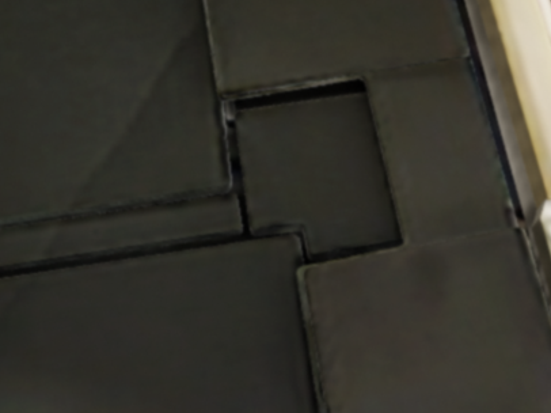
### I want to know how far the spot at (x=137, y=167) is from the camera.
Options: 26.4 centimetres | 47.5 centimetres | 14.7 centimetres
14.7 centimetres

### How far are the spot at (x=447, y=256) and the spot at (x=360, y=281) from each other, in centimetres?
1.5 centimetres

### What's the z-distance of the spot at (x=360, y=281) from the camera?
Options: 61.0 centimetres | 28.4 centimetres | 6.2 centimetres | 13.3 centimetres
13.3 centimetres

### Is the spot at (x=521, y=266) more than 30 centimetres from where the picture was taken?
Options: No | Yes
No

### What's the depth to the spot at (x=447, y=256)?
Options: 6.3 centimetres | 13.3 centimetres
13.3 centimetres

### Give the depth of the spot at (x=242, y=101) relative to the camera.
Options: 28.1 centimetres | 8.6 centimetres | 15.5 centimetres
15.5 centimetres

### Guess how far the spot at (x=120, y=122) is from the lens.
Options: 28.0 centimetres | 15.0 centimetres | 8.0 centimetres
15.0 centimetres

